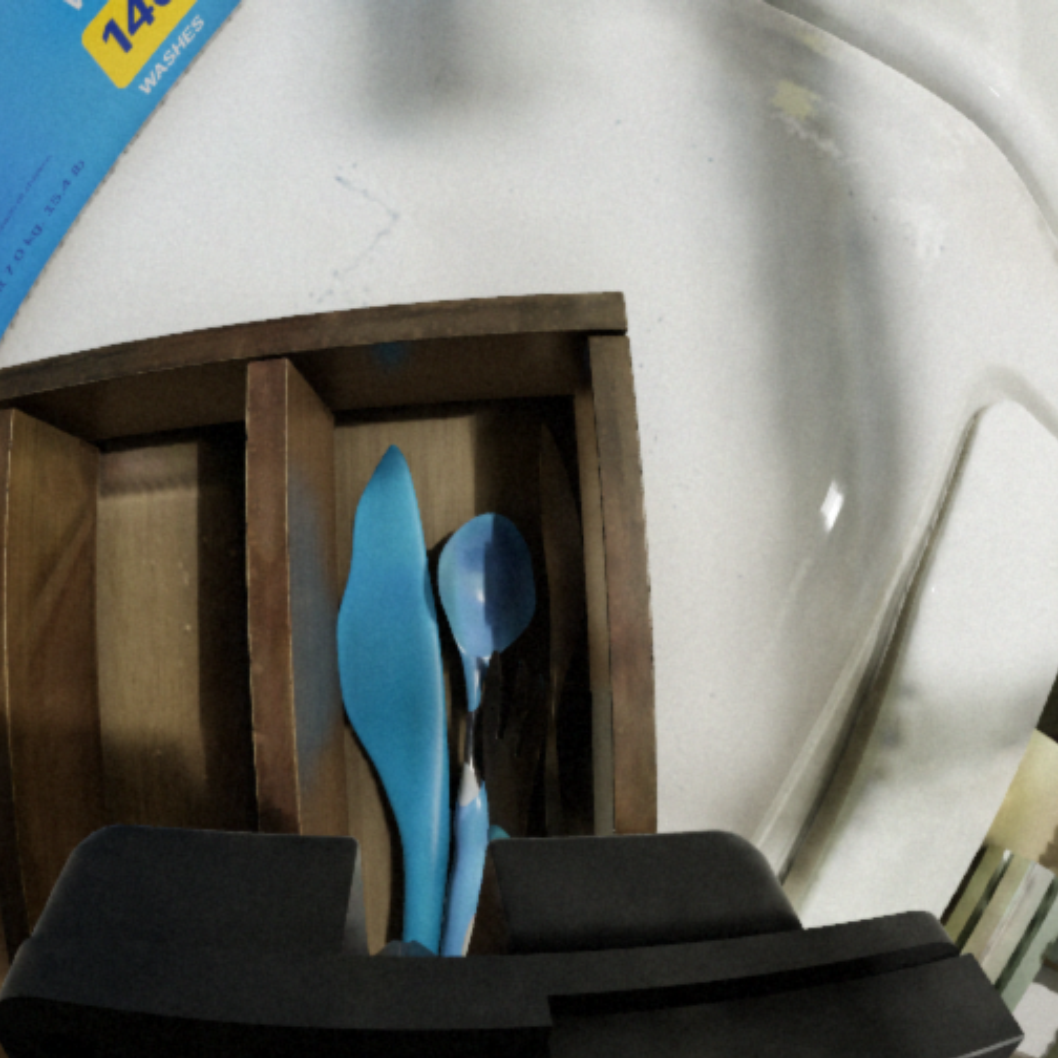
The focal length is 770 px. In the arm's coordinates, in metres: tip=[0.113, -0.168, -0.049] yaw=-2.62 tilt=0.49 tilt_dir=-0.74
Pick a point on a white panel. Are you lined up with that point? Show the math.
White panel: at (943, 777)
Where the gripper would land: (418, 916)
Error right in the picture ≈ 0.169 m
Error up in the picture ≈ 0.021 m
Picture right, in the arm's axes = (cos(yaw), sin(yaw)) = (cos(-2.62), sin(-2.62)) = (-0.867, -0.498)
Picture up, in the arm's axes = (-sin(yaw), cos(yaw)) = (0.498, -0.867)
Move = error right × picture right + error up × picture up = 0.169 × (-0.867, -0.498) + 0.021 × (0.498, -0.867) = (-0.136, -0.102) m
New position = tip + move = (0.113, -0.168) + (-0.136, -0.102) = (-0.023, -0.270) m
Distance to move = √((-0.136)² + (-0.102)²) = 0.170 m
Lined up (within 0.02 m)? 0.170 ≥ 0.02, so no
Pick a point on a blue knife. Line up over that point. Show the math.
Blue knife: at (376, 660)
Where the gripper would land: (418, 916)
Error right in the picture ≈ -0.012 m
Error up in the picture ≈ 0.061 m
Picture right, in the arm's axes = (cos(yaw), sin(yaw)) = (cos(-2.62), sin(-2.62)) = (-0.867, -0.498)
Picture up, in the arm's axes = (-sin(yaw), cos(yaw)) = (0.498, -0.867)
Move = error right × picture right + error up × picture up = -0.012 × (-0.867, -0.498) + 0.061 × (0.498, -0.867) = (0.041, -0.047) m
New position = tip + move = (0.113, -0.168) + (0.041, -0.047) = (0.154, -0.215) m
Distance to move = √(0.041² + (-0.047)²) = 0.062 m
Already lined up (within 0.02 m)? 0.062 ≥ 0.02, so no
